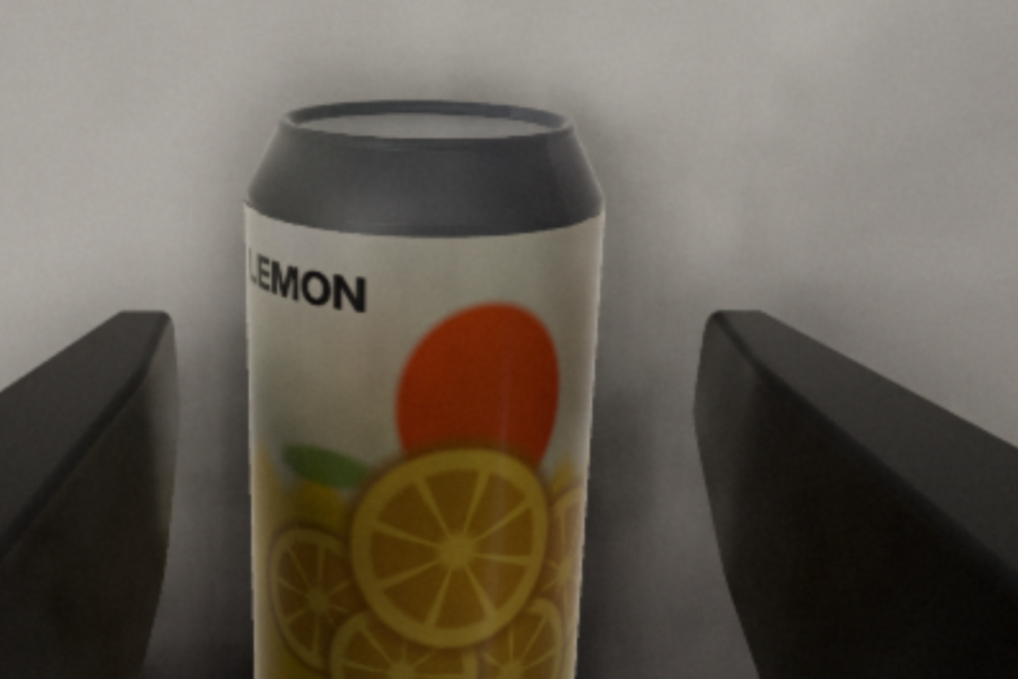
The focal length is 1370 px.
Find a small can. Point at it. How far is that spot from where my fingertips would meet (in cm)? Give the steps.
Where the fingertips would meet: pixel (438, 372), depth ≈ 11.1 cm
Small can: pixel (406, 334), depth ≈ 9.7 cm
Ahead = object depth - fingertip depth = 9.7 - 11.1 = -1.4 cm
Right of the fingertips ≈ -0.3 cm
Down from the fingertips ≈ -0.3 cm
Straight-line distance = √(ahead² + right² + down²) = √((-1.4)² + (-0.3)² + (-0.3)²) = 1.5 cm
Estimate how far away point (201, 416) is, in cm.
12.9
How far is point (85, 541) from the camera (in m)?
0.082
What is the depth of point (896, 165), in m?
0.123
